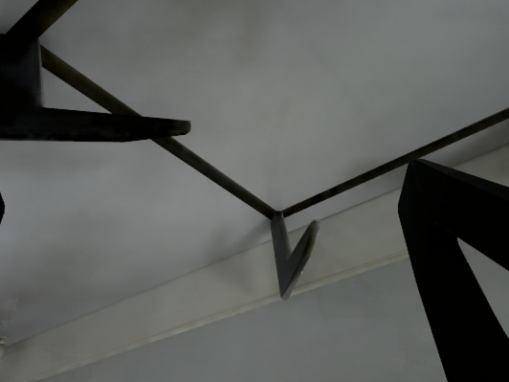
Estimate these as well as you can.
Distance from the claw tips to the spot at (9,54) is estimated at 13 centimeters.
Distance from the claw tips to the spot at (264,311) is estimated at 26 centimeters.
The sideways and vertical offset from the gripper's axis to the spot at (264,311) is 3 centimeters to the right and 22 centimeters down.
